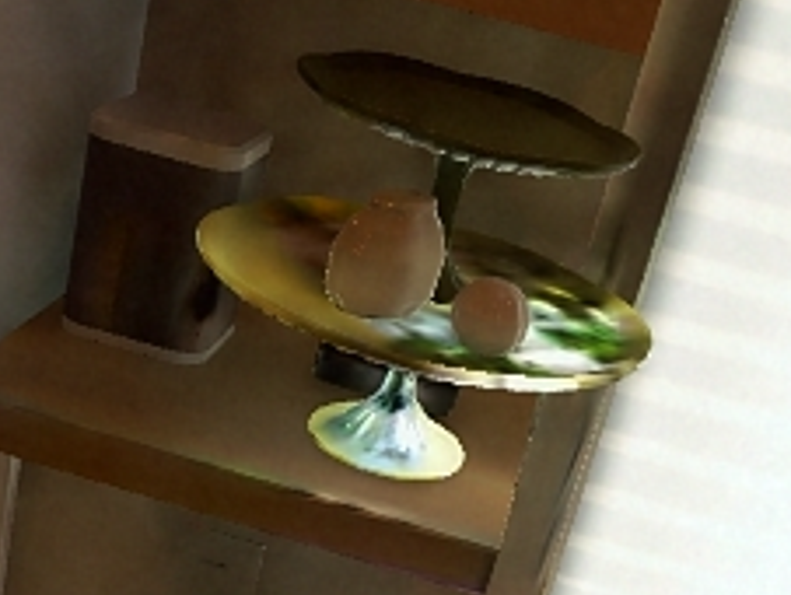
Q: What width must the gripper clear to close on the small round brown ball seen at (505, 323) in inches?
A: 2.0
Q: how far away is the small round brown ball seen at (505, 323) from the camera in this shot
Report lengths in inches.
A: 34.9
